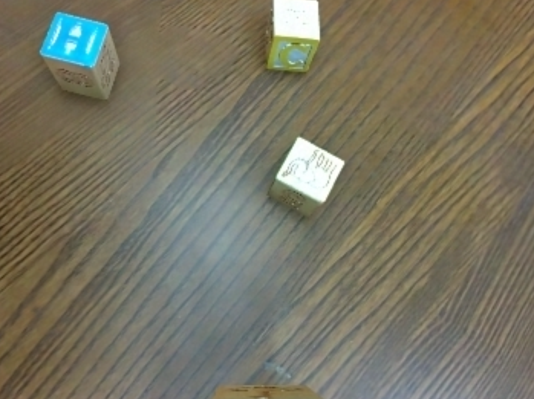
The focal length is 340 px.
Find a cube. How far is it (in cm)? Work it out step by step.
Position in the image: (80, 63)
Endpoints: (43, 46), (119, 65)
Size in pixels = sqrt((119 - 43)^2 + (65 - 46)^2) = 78 px
Physical size: about 4.5 cm
Distance = focal length * physical size / size in pixels = 340 * 4.5 / 78 = 19.6 cm
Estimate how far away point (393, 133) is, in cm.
23.9
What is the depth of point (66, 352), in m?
0.183
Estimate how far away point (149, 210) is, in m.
0.206
